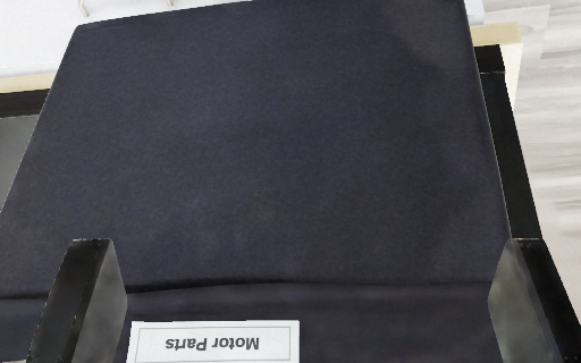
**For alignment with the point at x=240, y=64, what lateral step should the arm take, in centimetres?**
4.0 cm to the left, more or less.

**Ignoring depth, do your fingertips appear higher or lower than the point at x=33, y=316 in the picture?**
The fingertips are higher in the picture.

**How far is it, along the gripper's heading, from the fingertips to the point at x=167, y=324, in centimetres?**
10.2 cm.

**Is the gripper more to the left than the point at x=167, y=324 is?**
No

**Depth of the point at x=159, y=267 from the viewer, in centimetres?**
About 35.6 cm.

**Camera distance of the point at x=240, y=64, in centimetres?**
About 45.3 cm from the camera.

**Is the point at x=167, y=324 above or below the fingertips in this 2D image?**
The point at x=167, y=324 appears below the fingertips in the 2D image.

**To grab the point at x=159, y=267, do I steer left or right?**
From what I can see, left.

